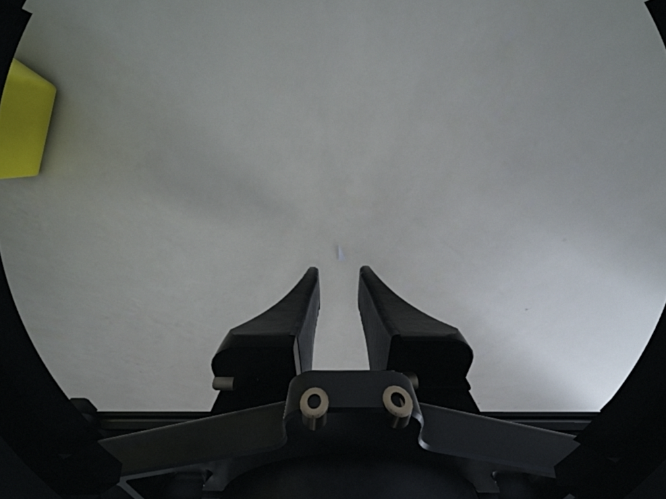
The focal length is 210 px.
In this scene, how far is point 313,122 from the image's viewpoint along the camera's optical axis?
4.92 inches

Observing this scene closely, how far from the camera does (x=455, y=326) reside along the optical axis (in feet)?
0.649

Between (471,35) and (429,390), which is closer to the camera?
(429,390)

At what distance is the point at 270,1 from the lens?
0.336 ft

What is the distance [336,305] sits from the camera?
0.185 m

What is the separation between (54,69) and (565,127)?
0.965 feet

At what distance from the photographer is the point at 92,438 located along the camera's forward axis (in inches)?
0.40

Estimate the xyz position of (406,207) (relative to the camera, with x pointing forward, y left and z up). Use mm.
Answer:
(148, -52, 30)

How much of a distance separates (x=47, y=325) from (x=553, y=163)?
42.6 cm

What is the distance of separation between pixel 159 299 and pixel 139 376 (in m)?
0.115

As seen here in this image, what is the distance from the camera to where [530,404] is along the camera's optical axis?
0.835 ft

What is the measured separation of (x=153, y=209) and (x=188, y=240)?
0.029m

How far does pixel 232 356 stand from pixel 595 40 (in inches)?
8.81

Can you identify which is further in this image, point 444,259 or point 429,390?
point 444,259

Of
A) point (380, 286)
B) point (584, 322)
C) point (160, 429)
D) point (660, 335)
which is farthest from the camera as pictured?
point (584, 322)

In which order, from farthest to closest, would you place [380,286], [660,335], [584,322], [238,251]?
[584,322] > [238,251] > [380,286] > [660,335]

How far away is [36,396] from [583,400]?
1.416 feet

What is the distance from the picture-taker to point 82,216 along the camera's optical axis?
147mm

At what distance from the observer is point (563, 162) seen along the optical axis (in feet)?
0.450

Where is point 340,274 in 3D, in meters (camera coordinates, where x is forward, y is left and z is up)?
(0.171, -0.006, -0.020)

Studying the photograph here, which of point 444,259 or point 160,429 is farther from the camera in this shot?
point 444,259

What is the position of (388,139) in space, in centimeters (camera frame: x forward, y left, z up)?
(12.9, -3.4, 6.8)

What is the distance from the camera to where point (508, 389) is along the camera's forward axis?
0.791 feet
